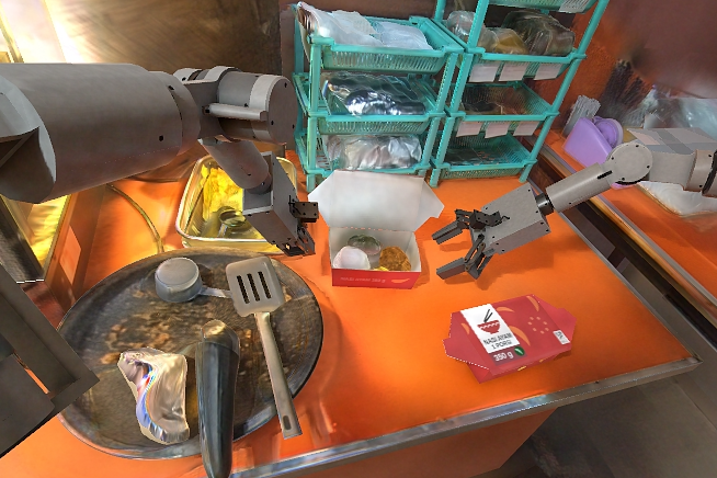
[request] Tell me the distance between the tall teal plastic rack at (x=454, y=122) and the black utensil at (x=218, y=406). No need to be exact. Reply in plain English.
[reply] Going straight from the tall teal plastic rack at (x=454, y=122) to the black utensil at (x=218, y=406) covers 76 cm.
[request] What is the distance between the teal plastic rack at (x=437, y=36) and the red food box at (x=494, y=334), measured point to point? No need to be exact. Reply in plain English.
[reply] The straight-line distance between the teal plastic rack at (x=437, y=36) and the red food box at (x=494, y=334) is 63 cm.
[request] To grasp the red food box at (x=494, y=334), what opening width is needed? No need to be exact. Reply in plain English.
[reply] The true width of the red food box at (x=494, y=334) is 12 cm.
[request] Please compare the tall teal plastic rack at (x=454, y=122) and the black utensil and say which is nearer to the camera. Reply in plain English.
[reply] Looking at the tall teal plastic rack at (x=454, y=122) and the black utensil, what sits nearer the lens is the black utensil.
